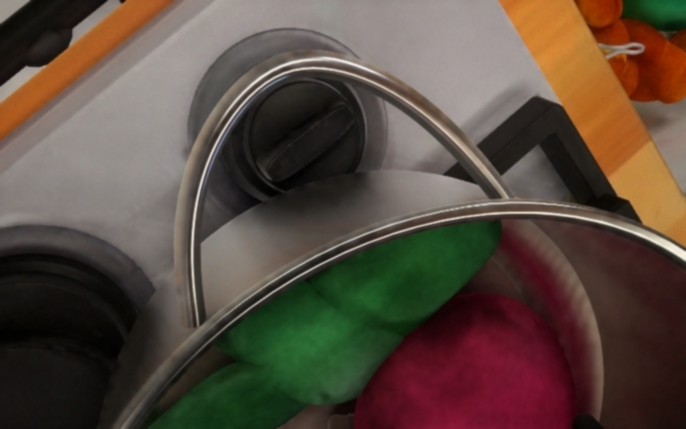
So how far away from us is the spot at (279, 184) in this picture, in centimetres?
15.0 centimetres

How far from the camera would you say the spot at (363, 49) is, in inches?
6.4 inches

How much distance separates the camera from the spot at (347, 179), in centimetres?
13.1 centimetres

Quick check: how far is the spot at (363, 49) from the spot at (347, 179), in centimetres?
4.7 centimetres

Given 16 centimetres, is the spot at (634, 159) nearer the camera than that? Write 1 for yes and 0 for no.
0

